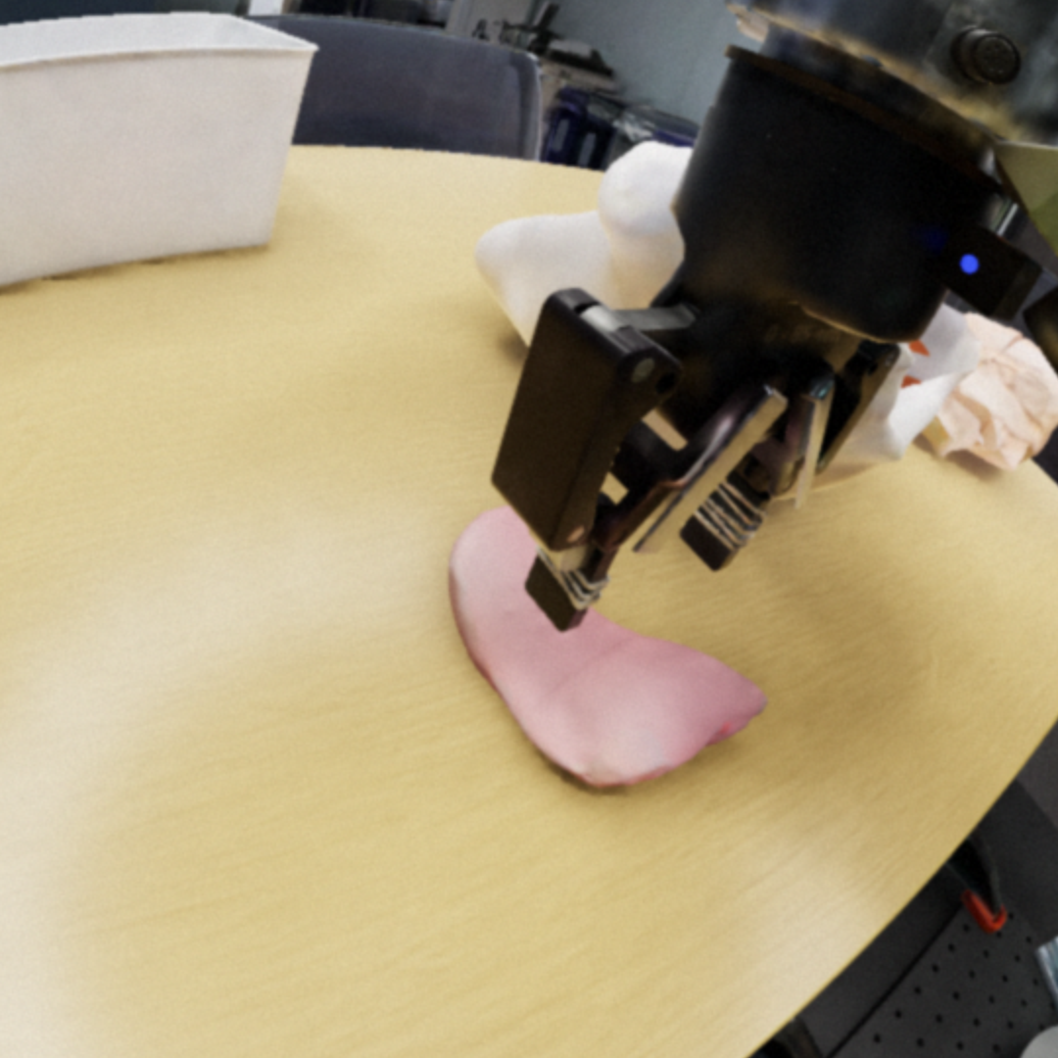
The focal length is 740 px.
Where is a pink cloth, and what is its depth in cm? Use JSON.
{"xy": [600, 702], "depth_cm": 26.7}
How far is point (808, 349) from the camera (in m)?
0.183
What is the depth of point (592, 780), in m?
0.257
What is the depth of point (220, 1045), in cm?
17.3
